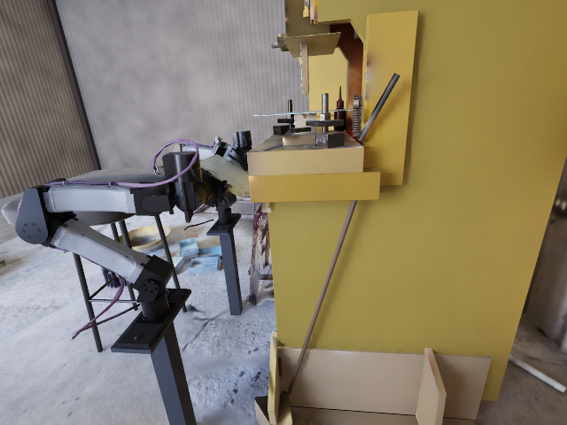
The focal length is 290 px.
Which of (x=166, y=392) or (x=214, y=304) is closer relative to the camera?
(x=166, y=392)

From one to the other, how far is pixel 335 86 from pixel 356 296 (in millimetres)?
2023

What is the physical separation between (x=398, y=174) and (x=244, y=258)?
1.51 meters

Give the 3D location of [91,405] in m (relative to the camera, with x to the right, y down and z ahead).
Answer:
(-0.702, 0.710, 1.034)

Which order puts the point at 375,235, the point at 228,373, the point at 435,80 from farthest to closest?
the point at 228,373, the point at 375,235, the point at 435,80

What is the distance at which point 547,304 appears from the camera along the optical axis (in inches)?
49.16

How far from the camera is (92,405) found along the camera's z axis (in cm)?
103.7

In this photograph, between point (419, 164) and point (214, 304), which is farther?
point (214, 304)

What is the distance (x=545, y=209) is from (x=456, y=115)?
31.2cm

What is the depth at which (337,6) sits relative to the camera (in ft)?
1.89

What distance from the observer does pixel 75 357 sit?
1.25m

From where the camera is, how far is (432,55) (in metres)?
0.59

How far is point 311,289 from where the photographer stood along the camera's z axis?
0.81 m

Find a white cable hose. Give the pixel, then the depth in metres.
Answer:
(511, 358), 1.124 metres

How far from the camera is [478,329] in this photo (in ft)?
2.65

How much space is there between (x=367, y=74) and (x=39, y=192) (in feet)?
2.32

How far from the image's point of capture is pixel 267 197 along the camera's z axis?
65.5 centimetres

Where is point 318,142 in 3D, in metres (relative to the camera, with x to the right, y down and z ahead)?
(0.079, -0.156, 0.643)
